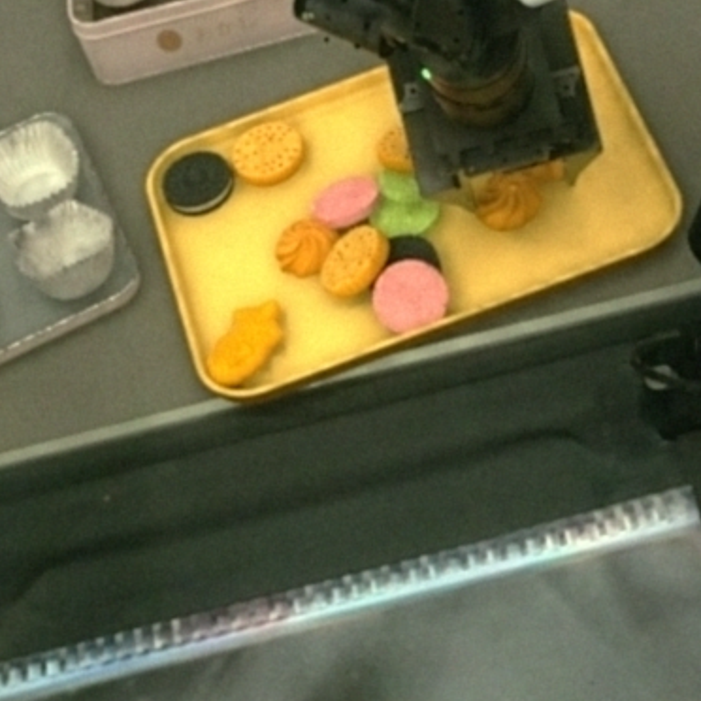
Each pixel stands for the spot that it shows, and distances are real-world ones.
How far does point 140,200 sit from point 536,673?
44.8 cm

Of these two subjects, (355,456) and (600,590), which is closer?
(600,590)

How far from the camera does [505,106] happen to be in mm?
1175

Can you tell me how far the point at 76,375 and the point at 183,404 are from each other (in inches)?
3.09

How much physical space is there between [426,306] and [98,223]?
23.3cm

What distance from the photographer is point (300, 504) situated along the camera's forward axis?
1.231m

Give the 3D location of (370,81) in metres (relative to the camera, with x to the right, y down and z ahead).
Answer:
(0.013, -0.176, 1.405)

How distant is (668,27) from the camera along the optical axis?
1.385 metres

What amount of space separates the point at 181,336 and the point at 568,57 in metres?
0.295

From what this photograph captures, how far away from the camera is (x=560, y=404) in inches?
48.33

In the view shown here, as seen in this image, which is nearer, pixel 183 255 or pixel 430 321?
pixel 430 321

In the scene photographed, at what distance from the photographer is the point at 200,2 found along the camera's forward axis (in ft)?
4.686

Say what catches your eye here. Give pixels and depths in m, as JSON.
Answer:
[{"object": "pink round cookie", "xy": [411, 304], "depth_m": 1.276}, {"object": "orange scalloped cookie", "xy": [513, 202], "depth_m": 1.302}]

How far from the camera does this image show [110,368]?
4.355 ft

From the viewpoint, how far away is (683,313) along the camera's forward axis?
1.260 m

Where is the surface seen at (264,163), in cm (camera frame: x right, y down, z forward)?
(-5.5, -12.0, 137.9)

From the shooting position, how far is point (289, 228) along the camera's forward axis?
133.2 cm
